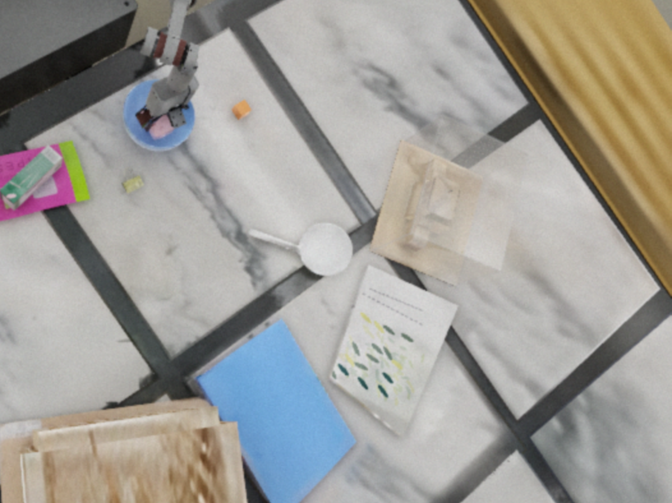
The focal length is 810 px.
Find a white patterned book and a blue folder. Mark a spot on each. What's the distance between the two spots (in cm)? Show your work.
White patterned book: pixel (385, 341), depth ~ 175.9 cm
Blue folder: pixel (279, 383), depth ~ 167.8 cm
Offset across the image ~ 24.5 cm
Depth offset = 175.9 - 167.8 = 8.1 cm
Distance = sqrt(offset across the image**2 + depth offset**2) = sqrt(24.5**2 + 8.1**2) = 25.8 cm
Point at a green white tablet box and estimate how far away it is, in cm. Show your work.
Position in the image: (31, 171)
Opposite edges: (5, 202), (57, 153)
Apparent size = sqrt((57 - 5)**2 + (202 - 153)**2) = 71 px
Real size ~ 13.7 cm
Distance = focal length * real size / apparent size = 810 * 13.7 / 71 = 156.3 cm
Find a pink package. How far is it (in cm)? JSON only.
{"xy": [72, 190], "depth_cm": 163.1}
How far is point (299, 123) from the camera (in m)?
1.824
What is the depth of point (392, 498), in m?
1.716
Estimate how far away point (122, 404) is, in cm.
158.7
